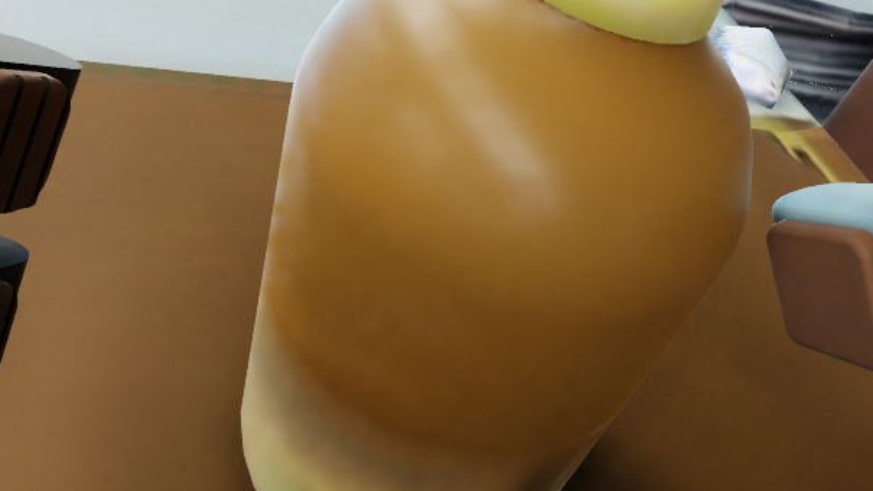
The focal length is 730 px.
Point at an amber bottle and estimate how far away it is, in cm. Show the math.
Position in the image: (394, 370)
Endpoints: (275, 189), (656, 361)
Size in the image = √((656 − 275)² + (361 − 189)²) = 418 px
True size ≈ 5.6 cm
Depth = focal length × true size ÷ size in the image = 730 × 5.6 ÷ 418 = 9.8 cm
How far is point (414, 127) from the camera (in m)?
0.079
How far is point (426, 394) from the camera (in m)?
0.095
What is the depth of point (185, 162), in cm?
19.5
